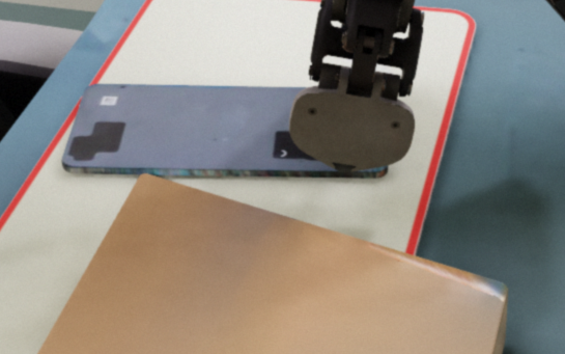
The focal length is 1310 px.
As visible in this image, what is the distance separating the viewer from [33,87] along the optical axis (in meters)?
1.50

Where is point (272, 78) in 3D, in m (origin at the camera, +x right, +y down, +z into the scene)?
(-0.006, -0.057, 0.751)

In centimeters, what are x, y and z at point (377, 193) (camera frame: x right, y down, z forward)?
(4.8, 0.8, 66.3)

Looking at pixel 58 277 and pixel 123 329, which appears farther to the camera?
pixel 58 277

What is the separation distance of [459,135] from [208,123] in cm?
13.6

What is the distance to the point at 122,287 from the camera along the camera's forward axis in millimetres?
567

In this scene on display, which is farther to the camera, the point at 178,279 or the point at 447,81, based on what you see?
the point at 447,81

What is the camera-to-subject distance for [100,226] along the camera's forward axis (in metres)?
0.65

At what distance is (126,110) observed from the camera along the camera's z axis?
722mm

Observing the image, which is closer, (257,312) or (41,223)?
(257,312)

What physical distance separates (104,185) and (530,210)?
0.715 ft

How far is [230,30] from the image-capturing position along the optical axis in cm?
79.4

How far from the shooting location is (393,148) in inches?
24.91

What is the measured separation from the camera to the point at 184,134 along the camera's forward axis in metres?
0.70

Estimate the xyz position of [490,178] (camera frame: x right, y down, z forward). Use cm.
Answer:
(10.7, 0.1, 67.5)

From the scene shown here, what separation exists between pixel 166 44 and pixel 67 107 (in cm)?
7.7

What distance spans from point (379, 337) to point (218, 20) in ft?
1.06

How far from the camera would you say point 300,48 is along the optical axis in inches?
30.49

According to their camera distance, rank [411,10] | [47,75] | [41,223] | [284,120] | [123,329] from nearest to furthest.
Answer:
[123,329] → [411,10] → [41,223] → [284,120] → [47,75]

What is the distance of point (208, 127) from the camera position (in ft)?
2.32

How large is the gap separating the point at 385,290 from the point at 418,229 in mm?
86

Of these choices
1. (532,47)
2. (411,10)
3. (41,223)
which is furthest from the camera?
(532,47)

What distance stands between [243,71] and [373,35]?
0.17 m
